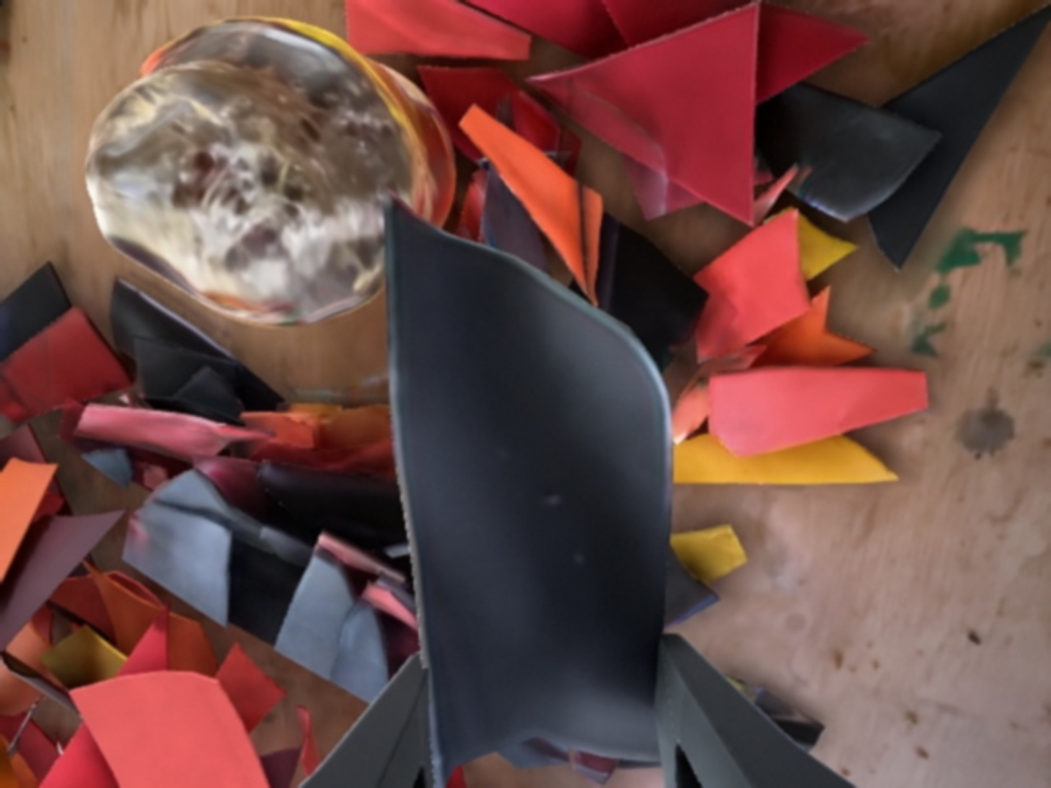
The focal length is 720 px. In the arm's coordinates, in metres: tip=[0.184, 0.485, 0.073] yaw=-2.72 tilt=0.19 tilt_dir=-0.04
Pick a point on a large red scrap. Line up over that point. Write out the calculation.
Large red scrap: pixel (698, 112)
Where the gripper would land: (606, 381)
Gap right in the picture: about 0.025 m
Gap up in the picture: about 0.085 m
Picture right, in the arm's axes = (cos(yaw), sin(yaw)) = (cos(-2.72), sin(-2.72)) = (-0.912, -0.409)
Picture up, in the arm's axes = (-sin(yaw), cos(yaw)) = (0.409, -0.912)
Move = gap right * picture right + gap up * picture up = 0.025 * (-0.912, -0.409) + 0.085 * (0.409, -0.912) = (0.012, -0.088) m
Target = tip + move = (0.184, 0.485) + (0.012, -0.088) = (0.196, 0.397) m
Length of the move = sqrt(0.012^2 + (-0.088)^2) = 0.089 m
Already lined up (within 0.02 m)? 0.089 >= 0.02, so no
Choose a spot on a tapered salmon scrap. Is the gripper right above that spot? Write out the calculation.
Tapered salmon scrap: pixel (789, 412)
Where the gripper would land: (606, 381)
Gap right in the picture: about 0.060 m
Gap up in the picture: about -0.008 m
Picture right, in the arm's axes = (cos(yaw), sin(yaw)) = (cos(-2.72), sin(-2.72)) = (-0.912, -0.409)
Picture up, in the arm's axes = (-sin(yaw), cos(yaw)) = (0.409, -0.912)
Move = gap right * picture right + gap up * picture up = 0.060 * (-0.912, -0.409) + (-0.008) * (0.409, -0.912) = (-0.058, -0.017) m
Target = tip + move = (0.184, 0.485) + (-0.058, -0.017) = (0.126, 0.468) m
Length of the move = sqrt((-0.058)^2 + (-0.017)^2) = 0.060 m
Lined up (within 0.02 m)? 0.060 >= 0.02, so no
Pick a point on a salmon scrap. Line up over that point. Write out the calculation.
Salmon scrap: pixel (748, 271)
Where the gripper would land: (606, 381)
Gap right in the picture: about 0.044 m
Gap up in the picture: about 0.039 m
Picture right, in the arm's axes = (cos(yaw), sin(yaw)) = (cos(-2.72), sin(-2.72)) = (-0.912, -0.409)
Picture up, in the arm's axes = (-sin(yaw), cos(yaw)) = (0.409, -0.912)
Move = gap right * picture right + gap up * picture up = 0.044 * (-0.912, -0.409) + 0.039 * (0.409, -0.912) = (-0.024, -0.054) m
Target = tip + move = (0.184, 0.485) + (-0.024, -0.054) = (0.160, 0.431) m
Length of the move = sqrt((-0.024)^2 + (-0.054)^2) = 0.059 m
Already lined up (within 0.02 m)? 0.059 >= 0.02, so no
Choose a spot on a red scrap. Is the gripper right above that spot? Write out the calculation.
Red scrap: pixel (69, 371)
Where the gripper would land: (606, 381)
Gap right in the picture: about -0.208 m
Gap up in the picture: about -0.003 m
Picture right, in the arm's axes = (cos(yaw), sin(yaw)) = (cos(-2.72), sin(-2.72)) = (-0.912, -0.409)
Picture up, in the arm's axes = (-sin(yaw), cos(yaw)) = (0.409, -0.912)
Move = gap right * picture right + gap up * picture up = -0.208 * (-0.912, -0.409) + (-0.003) * (0.409, -0.912) = (0.188, 0.088) m
Target = tip + move = (0.184, 0.485) + (0.188, 0.088) = (0.372, 0.573) m
Length of the move = sqrt(0.188^2 + 0.088^2) = 0.208 m
Lined up (within 0.02 m)? 0.208 >= 0.02, so no
